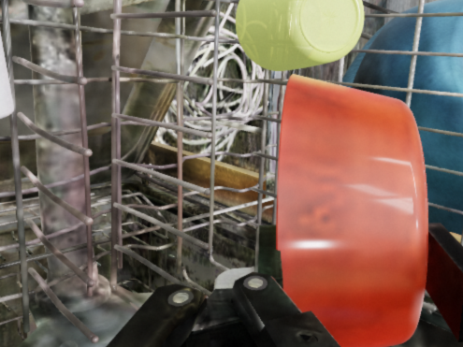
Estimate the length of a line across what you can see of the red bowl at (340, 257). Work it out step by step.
Physical size ~ 4.9 cm
Edges: (275, 214), (428, 214)
Size in the image = 428 - 275 = 153 px
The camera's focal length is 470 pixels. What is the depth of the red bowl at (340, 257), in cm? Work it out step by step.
Distance from the camera = focal length * physical size / size in the image = 470 * 4.9 / 153 = 15.1 cm
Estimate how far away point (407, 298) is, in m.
0.151
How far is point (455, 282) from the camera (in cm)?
13.3
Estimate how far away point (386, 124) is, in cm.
16.0
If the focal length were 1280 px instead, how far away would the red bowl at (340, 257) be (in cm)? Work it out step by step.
Distance from the camera = focal length * physical size / size in the image = 1280 * 4.9 / 153 = 41.0 cm
